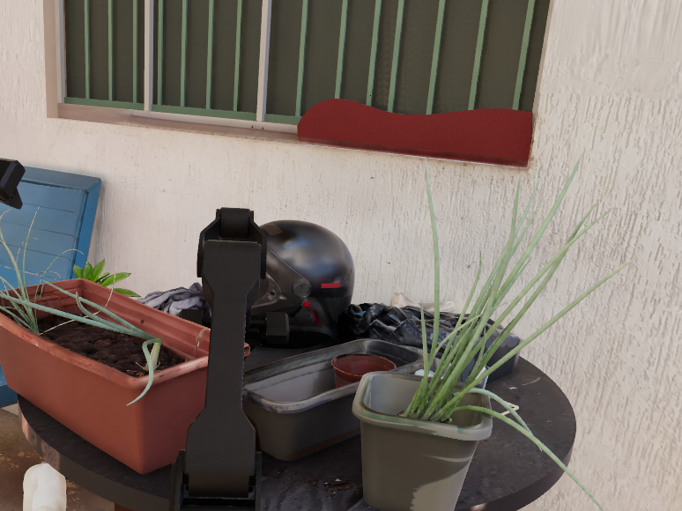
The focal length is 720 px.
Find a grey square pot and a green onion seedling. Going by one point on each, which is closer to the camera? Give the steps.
Grey square pot: pixel (401, 483), depth ≈ 87.0 cm
Green onion seedling: pixel (150, 370), depth ≈ 77.5 cm
Compare the depths: 77.5 < 87.0
Closer to the camera: green onion seedling
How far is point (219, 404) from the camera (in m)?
0.742
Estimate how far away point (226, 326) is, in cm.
79.8
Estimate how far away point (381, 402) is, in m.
0.975
